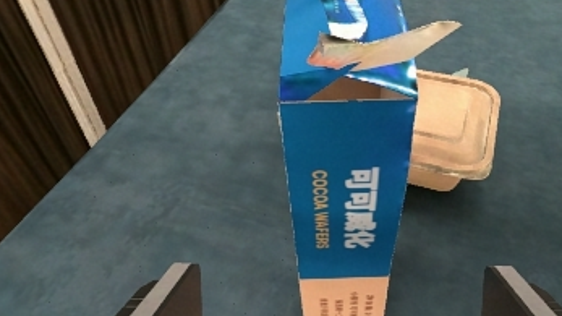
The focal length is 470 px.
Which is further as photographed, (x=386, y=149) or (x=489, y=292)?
(x=386, y=149)

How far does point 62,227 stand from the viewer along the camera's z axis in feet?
1.348

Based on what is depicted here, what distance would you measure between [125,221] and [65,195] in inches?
2.71

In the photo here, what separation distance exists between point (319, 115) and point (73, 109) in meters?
0.871

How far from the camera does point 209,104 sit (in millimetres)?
512

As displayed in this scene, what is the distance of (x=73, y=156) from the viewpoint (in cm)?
95.6

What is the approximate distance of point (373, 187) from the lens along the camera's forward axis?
20.1 centimetres

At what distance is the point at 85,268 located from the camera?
380mm

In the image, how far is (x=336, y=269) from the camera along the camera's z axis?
0.822 feet

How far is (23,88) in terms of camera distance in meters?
0.810

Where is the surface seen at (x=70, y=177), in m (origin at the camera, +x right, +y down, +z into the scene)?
(-0.191, 0.017, 0.452)

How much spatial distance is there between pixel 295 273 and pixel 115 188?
0.187m

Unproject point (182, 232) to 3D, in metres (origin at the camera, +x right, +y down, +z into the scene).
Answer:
(-0.080, 0.061, 0.395)

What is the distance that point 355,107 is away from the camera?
0.169m

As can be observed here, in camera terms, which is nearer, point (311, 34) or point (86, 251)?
point (311, 34)

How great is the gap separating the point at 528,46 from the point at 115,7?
0.731 metres

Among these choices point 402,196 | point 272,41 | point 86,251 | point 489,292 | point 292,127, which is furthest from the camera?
point 272,41

